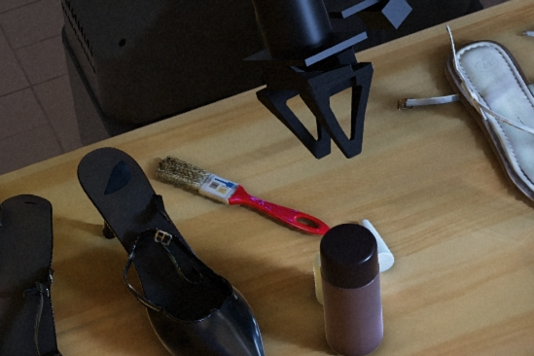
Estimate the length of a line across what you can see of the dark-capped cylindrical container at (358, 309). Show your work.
Real span ≈ 4.9 cm
Edge pixels: (323, 312), (382, 308)
Span in the image = √((382 - 323)² + (312 - 308)²) = 59 px
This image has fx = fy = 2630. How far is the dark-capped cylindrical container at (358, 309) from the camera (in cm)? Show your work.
Distance from the camera = focal length × real span / span in the image = 2630 × 4.9 / 59 = 218.4 cm
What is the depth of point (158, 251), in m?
2.295
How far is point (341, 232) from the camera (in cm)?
218.2
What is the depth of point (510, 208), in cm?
234.9
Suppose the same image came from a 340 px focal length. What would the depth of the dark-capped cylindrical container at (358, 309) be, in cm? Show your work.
Distance from the camera = focal length × real span / span in the image = 340 × 4.9 / 59 = 28.2 cm
